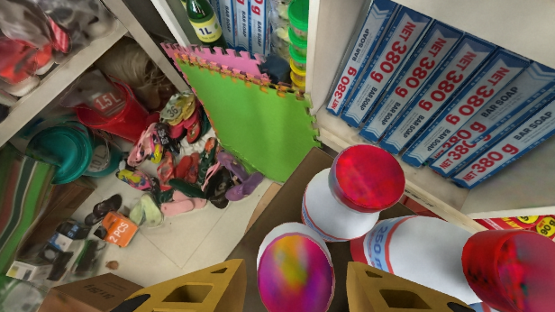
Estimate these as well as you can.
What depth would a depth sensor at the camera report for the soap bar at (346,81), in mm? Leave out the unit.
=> 628
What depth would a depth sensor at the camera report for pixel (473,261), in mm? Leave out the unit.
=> 68
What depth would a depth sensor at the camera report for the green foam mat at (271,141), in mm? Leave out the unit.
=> 874
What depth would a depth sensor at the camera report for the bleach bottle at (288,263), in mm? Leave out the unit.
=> 72
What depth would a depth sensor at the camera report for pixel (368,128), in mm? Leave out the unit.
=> 655
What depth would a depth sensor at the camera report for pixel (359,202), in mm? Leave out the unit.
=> 76
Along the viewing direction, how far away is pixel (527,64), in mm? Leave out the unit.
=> 381
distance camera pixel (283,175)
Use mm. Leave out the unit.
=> 1063
